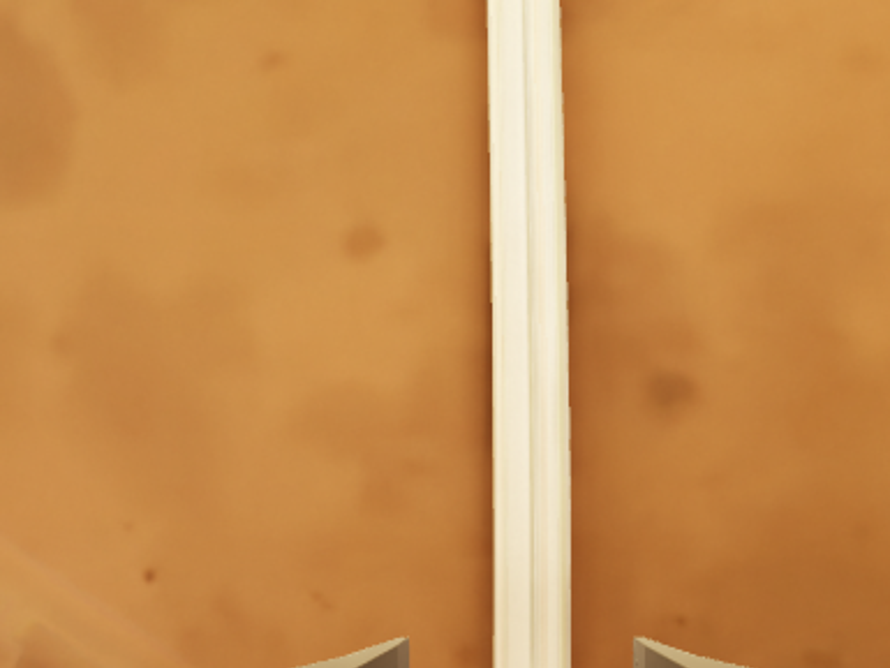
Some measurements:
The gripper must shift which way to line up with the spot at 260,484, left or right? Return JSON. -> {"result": "left"}
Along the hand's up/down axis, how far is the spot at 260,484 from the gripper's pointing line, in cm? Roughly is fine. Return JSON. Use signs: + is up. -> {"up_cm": 3}
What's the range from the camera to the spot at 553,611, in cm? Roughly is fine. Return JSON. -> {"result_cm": 20}
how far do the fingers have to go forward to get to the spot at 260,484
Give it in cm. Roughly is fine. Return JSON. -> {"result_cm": 5}
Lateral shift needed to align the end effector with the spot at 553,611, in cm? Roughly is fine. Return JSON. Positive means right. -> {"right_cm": 1}
